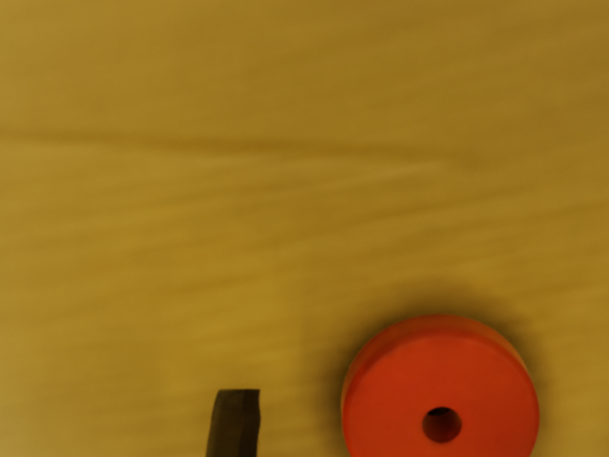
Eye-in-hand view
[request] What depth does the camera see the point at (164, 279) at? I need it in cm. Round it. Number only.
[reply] 18
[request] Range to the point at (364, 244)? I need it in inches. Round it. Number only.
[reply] 7
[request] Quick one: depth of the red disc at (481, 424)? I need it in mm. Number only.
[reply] 180
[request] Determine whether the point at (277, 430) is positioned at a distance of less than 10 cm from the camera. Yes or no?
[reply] no
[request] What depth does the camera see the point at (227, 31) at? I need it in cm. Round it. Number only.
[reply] 17
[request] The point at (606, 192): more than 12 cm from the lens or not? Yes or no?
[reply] yes
